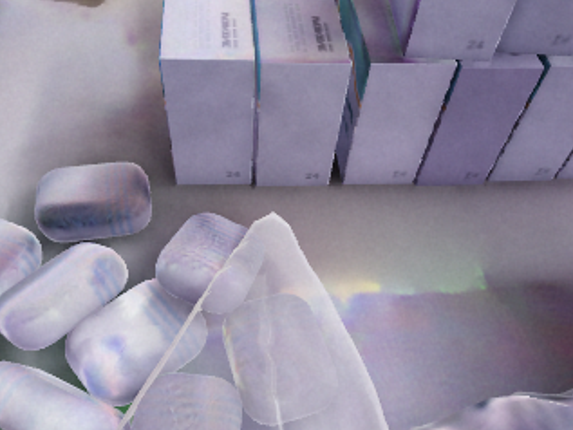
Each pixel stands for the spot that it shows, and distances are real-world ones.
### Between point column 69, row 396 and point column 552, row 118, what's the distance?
about 29.0 cm

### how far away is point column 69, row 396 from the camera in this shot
about 20.0 cm

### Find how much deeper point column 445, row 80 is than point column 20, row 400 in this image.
about 8.9 cm

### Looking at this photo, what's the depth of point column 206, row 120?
about 29.3 cm

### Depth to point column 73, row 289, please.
about 23.7 cm

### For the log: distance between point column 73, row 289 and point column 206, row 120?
about 11.3 cm

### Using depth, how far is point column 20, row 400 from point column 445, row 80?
about 24.5 cm

